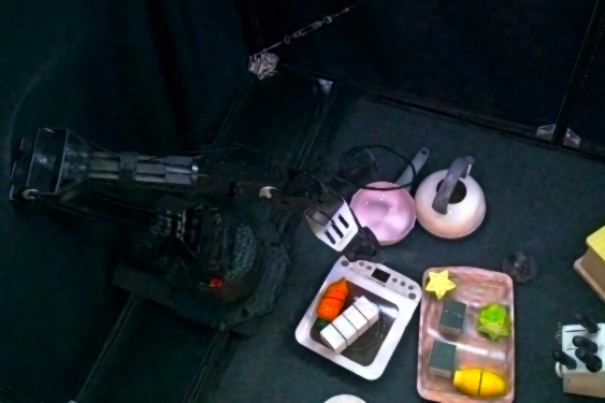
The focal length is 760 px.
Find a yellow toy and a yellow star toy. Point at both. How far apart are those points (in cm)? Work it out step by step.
Yellow toy: at (465, 376), depth ≈ 116.2 cm
Yellow star toy: at (437, 283), depth ≈ 124.5 cm
Gap in the image plane ≈ 13.2 cm
Depth gap = 124.5 - 116.2 = 8.3 cm
Distance = √(gap in the image plane² + depth gap²) = √(13.2² + 8.3²) = 15.6 cm
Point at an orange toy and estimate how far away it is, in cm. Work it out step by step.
Location: (328, 310)
Edges: (319, 326), (333, 298)
Span in pixels = √((333 - 319)² + (326 - 298)²) = 31 px
Real span ≈ 4.8 cm
Depth = focal length · real span / span in pixels = 760 · 4.8 / 31 = 117.7 cm
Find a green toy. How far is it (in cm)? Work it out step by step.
Location: (493, 325)
Edges: (490, 337), (500, 304)
Span in pixels = √((500 - 490)² + (337 - 304)²) = 34 px
Real span ≈ 5.5 cm
Depth = focal length · real span / span in pixels = 760 · 5.5 / 34 = 122.9 cm
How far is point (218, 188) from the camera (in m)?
1.024
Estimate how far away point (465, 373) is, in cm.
116.7
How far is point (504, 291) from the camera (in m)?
1.264
